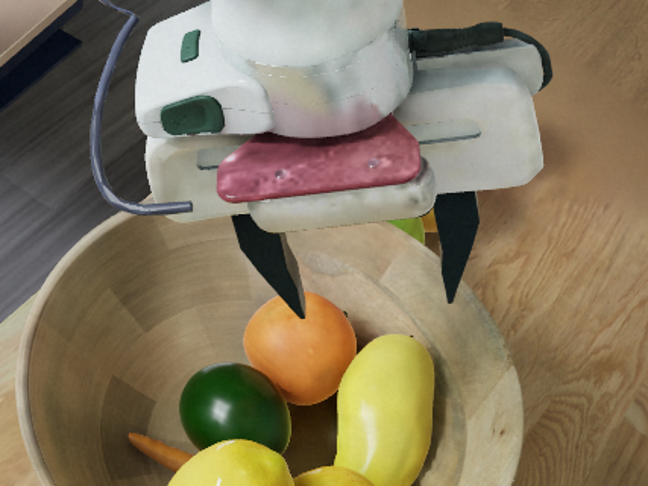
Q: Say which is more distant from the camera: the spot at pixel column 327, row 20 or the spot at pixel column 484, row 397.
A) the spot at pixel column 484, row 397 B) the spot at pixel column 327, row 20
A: A) the spot at pixel column 484, row 397
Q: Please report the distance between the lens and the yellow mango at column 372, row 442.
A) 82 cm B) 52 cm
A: A) 82 cm
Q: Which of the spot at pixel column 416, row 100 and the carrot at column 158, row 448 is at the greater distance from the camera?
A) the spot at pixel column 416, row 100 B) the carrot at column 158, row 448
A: B) the carrot at column 158, row 448
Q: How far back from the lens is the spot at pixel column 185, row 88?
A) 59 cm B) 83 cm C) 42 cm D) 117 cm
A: A) 59 cm
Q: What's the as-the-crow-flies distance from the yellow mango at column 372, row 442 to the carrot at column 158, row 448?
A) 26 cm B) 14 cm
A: B) 14 cm
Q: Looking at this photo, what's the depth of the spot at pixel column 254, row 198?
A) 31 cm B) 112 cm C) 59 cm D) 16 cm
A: C) 59 cm
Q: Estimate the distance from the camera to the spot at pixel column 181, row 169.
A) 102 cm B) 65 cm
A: B) 65 cm
